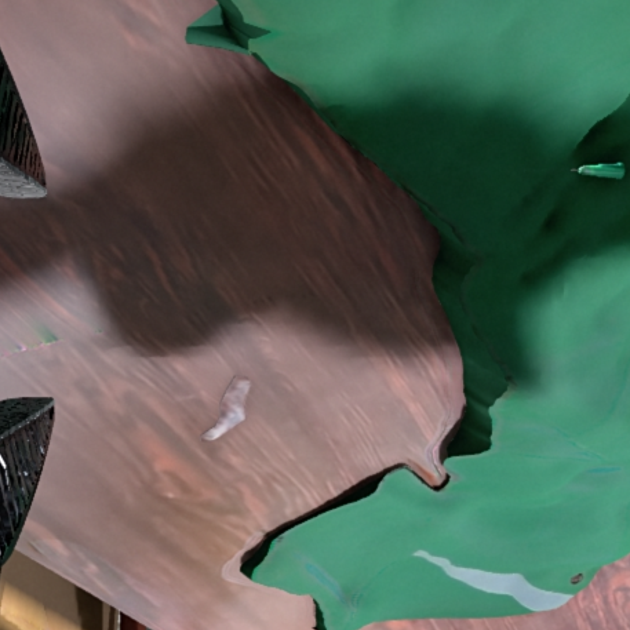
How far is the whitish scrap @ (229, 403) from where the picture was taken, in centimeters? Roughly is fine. 46
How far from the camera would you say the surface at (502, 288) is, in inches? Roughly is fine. 16
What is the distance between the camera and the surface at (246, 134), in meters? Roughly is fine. 0.35
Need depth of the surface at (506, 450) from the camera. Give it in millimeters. 474
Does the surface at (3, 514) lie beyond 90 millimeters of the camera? yes
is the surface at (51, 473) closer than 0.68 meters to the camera yes
